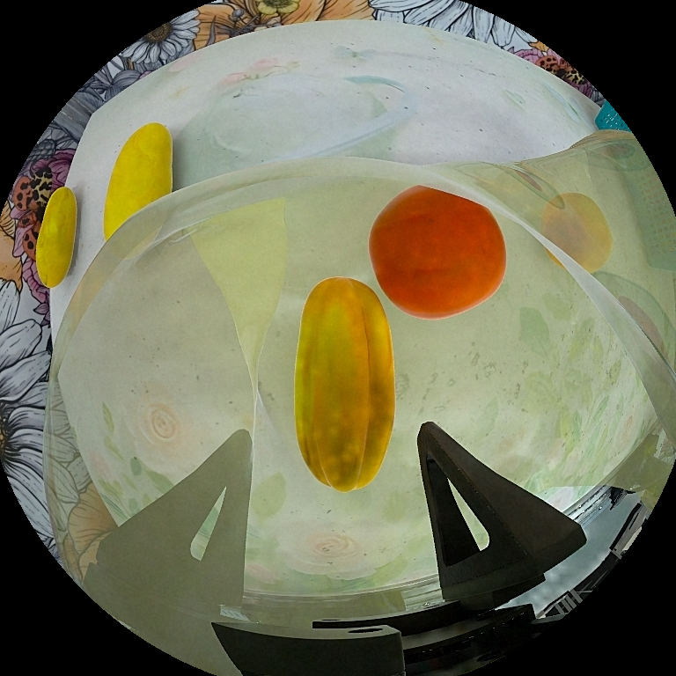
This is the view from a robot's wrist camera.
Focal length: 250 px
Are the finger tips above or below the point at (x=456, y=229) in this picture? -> Below.
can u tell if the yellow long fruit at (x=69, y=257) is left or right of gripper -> left
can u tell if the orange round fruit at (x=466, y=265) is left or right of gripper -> right
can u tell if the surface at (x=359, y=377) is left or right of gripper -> right
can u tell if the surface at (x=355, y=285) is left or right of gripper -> right
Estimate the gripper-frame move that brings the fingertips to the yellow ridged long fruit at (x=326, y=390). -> 0.3 centimetres left, then 1.7 centimetres up, then 1.3 centimetres forward.
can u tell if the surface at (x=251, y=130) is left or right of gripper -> left
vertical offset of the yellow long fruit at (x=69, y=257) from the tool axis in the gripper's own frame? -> 9.1 centimetres up.
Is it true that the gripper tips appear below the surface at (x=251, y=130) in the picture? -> Yes.
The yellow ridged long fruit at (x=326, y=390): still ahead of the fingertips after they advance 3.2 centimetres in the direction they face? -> No.
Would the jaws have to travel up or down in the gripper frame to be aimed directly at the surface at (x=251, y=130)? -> Up.
